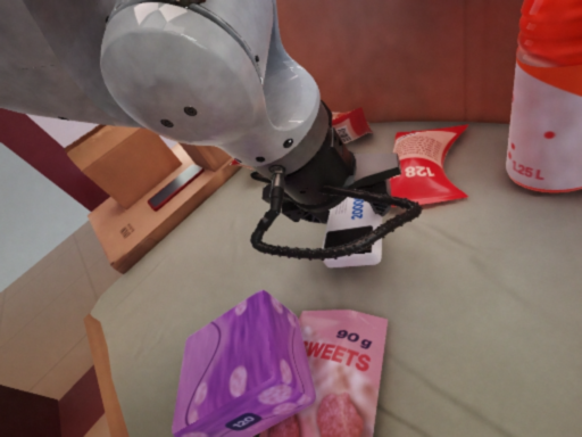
Query: Please tell me whether the phone near (x=177, y=188) or point (x=263, y=335) is farther from the camera. Format: JSON
Result: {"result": "phone near (x=177, y=188)"}
Query: Find the real distance, not the image one, between point (x=148, y=414) and the phone near (x=177, y=188). (in inches) Format: JSON
Result: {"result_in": 19.2}
Query: If I'm looking through this camera, how far away is point (x=165, y=421) (inches)? Format: JSON
Result: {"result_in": 12.9}
Query: So how far away from us is the open brown box near (x=107, y=147) in this picture (inches)? Format: JSON
Result: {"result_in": 27.6}
Query: Depth reading at point (x=148, y=414) (inches)? Format: JSON
Result: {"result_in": 13.6}
Query: From where this photo was taken, how far away is point (x=219, y=153) (inches)? Format: JSON
Result: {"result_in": 26.6}
Query: For this image, determine the depth of point (x=374, y=297). (in inches) Format: JSON
Result: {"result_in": 12.7}
